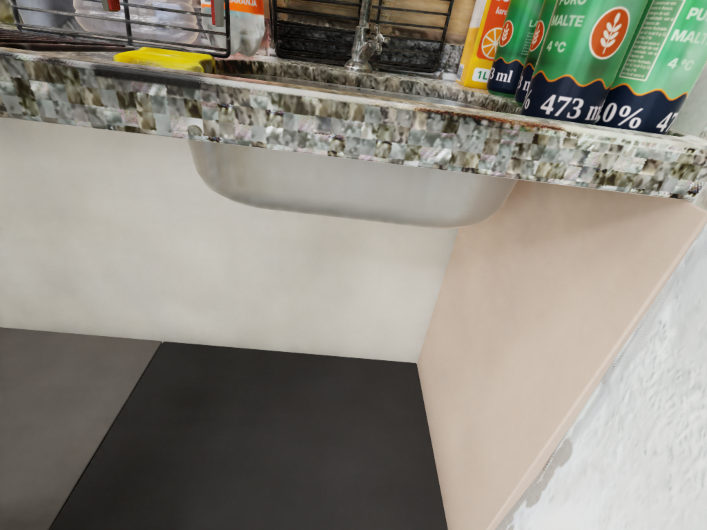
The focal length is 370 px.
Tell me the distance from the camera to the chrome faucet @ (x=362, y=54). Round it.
63 centimeters
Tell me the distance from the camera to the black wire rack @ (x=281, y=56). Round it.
67 centimeters
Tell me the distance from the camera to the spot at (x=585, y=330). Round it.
43 centimeters
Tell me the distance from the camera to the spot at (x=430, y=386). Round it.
99 centimeters
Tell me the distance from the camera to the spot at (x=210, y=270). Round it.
96 centimeters
